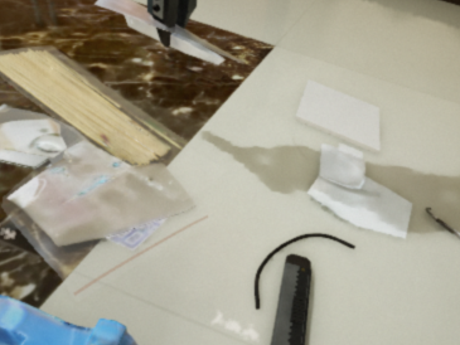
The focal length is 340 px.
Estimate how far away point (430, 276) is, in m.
0.337
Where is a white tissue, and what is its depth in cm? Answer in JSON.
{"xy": [335, 186], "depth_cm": 39.9}
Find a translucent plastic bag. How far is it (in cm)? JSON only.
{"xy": [114, 233], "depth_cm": 29.2}
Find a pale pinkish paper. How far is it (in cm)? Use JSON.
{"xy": [179, 38], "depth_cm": 28.9}
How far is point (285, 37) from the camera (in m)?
0.781
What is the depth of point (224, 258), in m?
0.305
